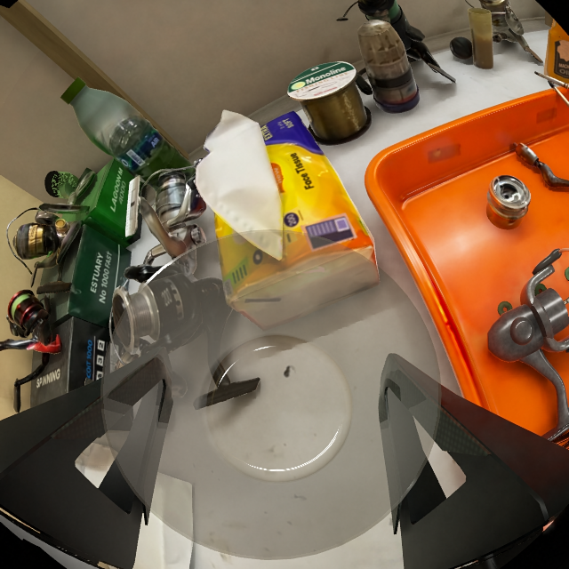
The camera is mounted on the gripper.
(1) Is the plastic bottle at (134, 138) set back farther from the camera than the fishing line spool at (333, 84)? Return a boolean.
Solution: True
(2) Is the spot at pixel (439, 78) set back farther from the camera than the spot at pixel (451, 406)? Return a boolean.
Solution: True
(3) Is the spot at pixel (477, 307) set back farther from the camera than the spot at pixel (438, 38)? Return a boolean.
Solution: False
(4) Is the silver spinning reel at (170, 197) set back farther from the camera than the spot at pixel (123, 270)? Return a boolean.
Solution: False
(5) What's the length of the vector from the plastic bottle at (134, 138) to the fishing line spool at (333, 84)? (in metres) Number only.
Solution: 0.222
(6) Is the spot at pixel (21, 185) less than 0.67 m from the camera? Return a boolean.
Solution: True
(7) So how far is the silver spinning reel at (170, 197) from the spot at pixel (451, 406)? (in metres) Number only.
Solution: 0.297
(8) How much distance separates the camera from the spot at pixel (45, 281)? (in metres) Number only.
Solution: 0.329
